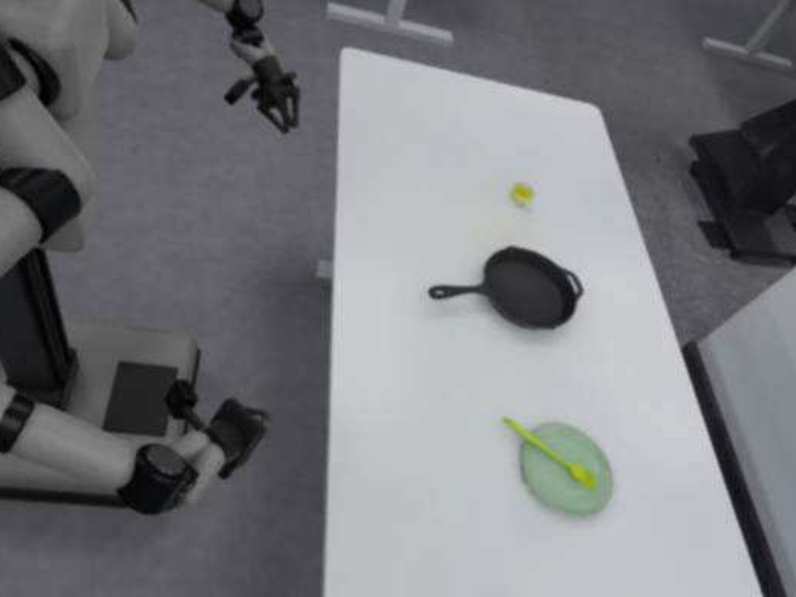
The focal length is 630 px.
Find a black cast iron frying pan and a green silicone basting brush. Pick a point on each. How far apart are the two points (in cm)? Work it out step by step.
Black cast iron frying pan: pixel (516, 276), depth ≈ 141.8 cm
Green silicone basting brush: pixel (588, 482), depth ≈ 115.9 cm
Difference across the image ≈ 41.2 cm
Depth difference = 141.8 - 115.9 = 25.9 cm
Distance = sqrt(difference across the image^2 + depth difference^2) = sqrt(41.2^2 + 25.9^2) = 48.7 cm
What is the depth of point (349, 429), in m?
1.110
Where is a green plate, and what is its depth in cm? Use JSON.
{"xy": [567, 490], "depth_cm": 114.7}
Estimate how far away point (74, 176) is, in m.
0.761
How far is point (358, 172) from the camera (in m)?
1.483
